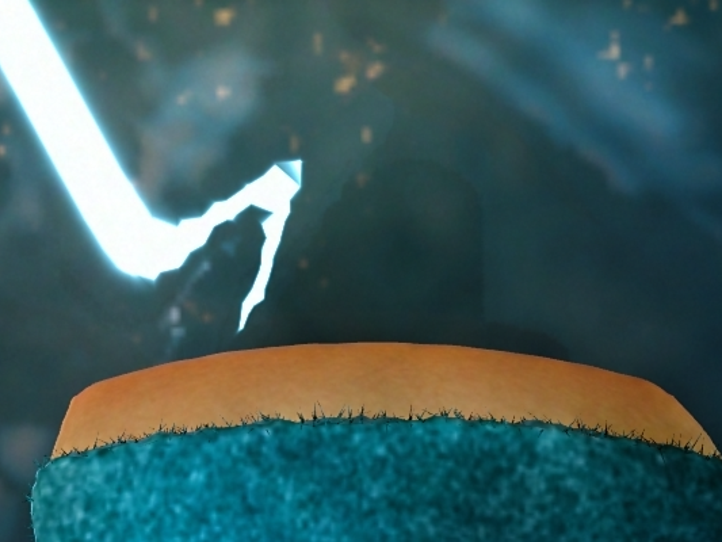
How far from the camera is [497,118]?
11.7 centimetres

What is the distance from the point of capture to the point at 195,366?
0.288 ft

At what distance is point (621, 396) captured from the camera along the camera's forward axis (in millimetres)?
81

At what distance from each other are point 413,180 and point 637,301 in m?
0.030

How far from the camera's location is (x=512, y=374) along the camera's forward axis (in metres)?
0.082

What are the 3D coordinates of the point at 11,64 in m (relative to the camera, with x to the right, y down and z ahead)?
(-0.042, -0.025, 0.118)

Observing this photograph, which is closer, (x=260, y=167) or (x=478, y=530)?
(x=478, y=530)

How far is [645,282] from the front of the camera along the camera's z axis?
11.7cm

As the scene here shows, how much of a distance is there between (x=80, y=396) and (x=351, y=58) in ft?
0.172

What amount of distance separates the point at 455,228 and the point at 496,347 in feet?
0.049

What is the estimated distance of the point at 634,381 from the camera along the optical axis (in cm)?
8.9

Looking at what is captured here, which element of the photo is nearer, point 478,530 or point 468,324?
point 478,530

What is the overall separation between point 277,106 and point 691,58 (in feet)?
0.162

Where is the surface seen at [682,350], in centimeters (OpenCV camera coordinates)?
(3.8, 0.9, 11.7)

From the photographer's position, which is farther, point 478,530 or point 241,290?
point 241,290

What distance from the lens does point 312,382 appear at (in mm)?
78

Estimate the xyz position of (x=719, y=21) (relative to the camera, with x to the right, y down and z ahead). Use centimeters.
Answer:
(4.2, -3.0, 11.8)

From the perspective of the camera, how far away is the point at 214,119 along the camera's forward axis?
11.8cm

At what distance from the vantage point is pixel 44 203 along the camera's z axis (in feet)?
0.387
